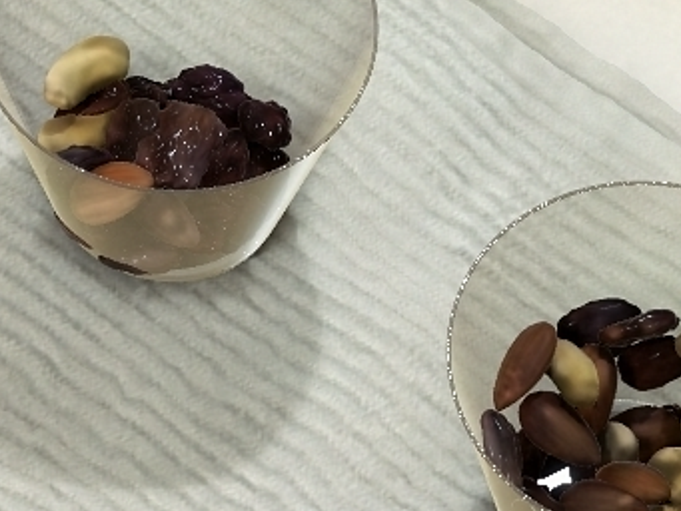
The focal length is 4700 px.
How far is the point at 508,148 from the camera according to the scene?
3.602 feet

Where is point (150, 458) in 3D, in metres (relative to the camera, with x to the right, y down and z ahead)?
(-0.042, 0.045, 1.048)

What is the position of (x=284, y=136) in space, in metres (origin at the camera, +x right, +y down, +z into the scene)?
(-0.013, -0.027, 1.071)

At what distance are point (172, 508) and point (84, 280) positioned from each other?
0.195ft

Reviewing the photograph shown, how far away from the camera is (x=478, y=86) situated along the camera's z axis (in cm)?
110.4

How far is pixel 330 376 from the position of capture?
1064 mm

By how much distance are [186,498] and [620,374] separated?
0.100 metres

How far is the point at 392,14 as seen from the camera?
1110 mm

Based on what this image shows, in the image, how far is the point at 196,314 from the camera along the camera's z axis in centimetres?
106.7

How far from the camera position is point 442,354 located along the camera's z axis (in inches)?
41.95

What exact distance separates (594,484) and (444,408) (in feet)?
0.174

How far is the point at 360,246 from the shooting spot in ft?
3.542

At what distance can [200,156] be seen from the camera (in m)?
1.064
